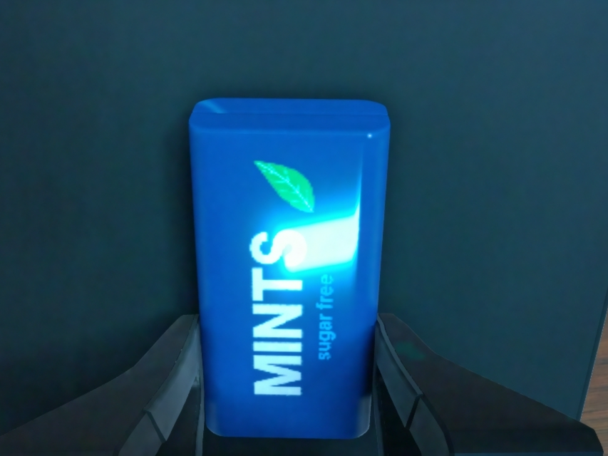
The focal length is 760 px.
**Question:** The mint box at pixel 291,226 is how far from the spot at 85,401? No need to be exact.
**Answer:** approx. 5 centimeters

**Question:** quick check: the spot at 68,198 or the mint box at pixel 291,226 closer to cam?
**Answer:** the mint box at pixel 291,226

**Question:** What's the difference between how far the spot at 338,95 is and how far the spot at 85,401 is from the camera? No need to be exact.
**Answer:** approx. 4 centimeters

